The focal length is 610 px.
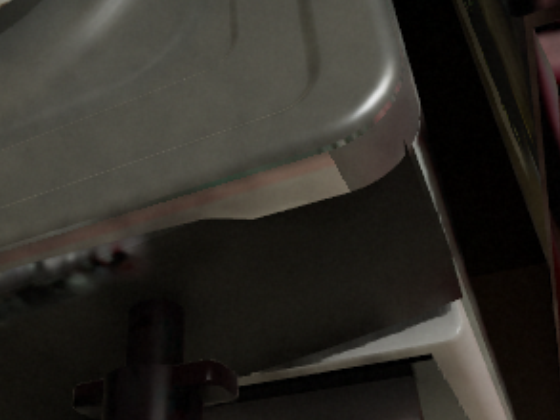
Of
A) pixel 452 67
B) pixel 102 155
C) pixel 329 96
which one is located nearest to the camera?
pixel 329 96

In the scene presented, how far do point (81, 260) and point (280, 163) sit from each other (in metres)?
0.06

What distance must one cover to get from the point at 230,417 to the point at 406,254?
0.10 metres

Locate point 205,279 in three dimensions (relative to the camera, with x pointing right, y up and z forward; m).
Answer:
(-0.019, -0.018, 0.156)

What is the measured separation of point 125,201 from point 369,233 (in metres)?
0.06

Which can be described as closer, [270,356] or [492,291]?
[270,356]

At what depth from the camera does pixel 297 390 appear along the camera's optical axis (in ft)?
0.72

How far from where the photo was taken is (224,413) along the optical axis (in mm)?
228

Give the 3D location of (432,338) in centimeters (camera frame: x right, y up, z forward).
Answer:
(4.6, -4.0, 19.7)

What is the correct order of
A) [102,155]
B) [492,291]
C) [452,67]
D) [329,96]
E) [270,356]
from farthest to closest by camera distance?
[452,67] > [492,291] > [270,356] > [102,155] > [329,96]

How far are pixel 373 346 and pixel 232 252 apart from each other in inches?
2.92

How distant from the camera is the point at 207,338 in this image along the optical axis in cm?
17.9

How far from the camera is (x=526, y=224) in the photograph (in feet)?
0.89

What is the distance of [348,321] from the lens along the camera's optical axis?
0.18 metres

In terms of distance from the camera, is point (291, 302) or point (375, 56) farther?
point (291, 302)

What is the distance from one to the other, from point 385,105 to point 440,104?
8.14 inches

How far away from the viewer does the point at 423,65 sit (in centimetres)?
33.4

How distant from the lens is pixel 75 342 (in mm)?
171

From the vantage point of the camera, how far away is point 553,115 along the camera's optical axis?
16.2 cm

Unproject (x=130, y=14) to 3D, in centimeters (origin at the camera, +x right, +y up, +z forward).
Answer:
(-4.7, 6.1, 18.7)

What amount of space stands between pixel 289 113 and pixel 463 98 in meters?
0.21

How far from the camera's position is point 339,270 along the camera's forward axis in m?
0.16

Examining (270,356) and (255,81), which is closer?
(255,81)
